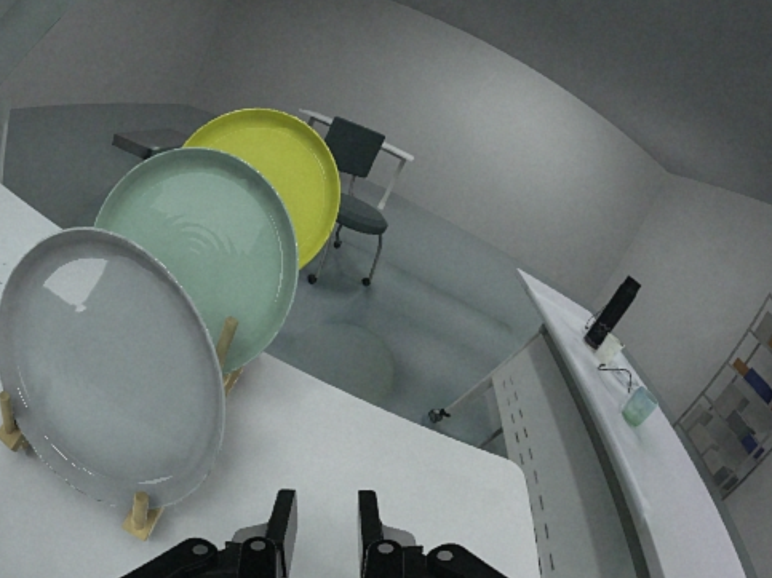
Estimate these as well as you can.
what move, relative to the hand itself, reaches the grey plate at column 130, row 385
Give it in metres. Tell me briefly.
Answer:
That's 0.122 m left, 0.035 m up and 0.052 m forward.
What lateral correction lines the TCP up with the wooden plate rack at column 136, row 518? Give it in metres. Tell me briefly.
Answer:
Estimate: 0.121 m left.
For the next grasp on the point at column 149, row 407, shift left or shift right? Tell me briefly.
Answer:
That's left.
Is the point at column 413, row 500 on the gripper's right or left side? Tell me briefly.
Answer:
Right, as far as I can tell.
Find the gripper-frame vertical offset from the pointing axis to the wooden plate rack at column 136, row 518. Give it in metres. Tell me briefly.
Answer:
Moving 0.049 m down aligns it.
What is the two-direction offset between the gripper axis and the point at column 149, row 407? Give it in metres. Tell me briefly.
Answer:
The gripper should go 0.110 m left and 0.021 m up.
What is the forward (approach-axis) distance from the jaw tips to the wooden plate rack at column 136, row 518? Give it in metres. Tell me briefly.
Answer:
Around 0.030 m forward.
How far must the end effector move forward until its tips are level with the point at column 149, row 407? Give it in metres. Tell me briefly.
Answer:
The point at column 149, row 407 is 0.053 m ahead.
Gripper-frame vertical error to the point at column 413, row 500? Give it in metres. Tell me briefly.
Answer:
It's 0.124 m down.
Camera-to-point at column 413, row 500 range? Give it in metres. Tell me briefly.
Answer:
Depth: 0.318 m.
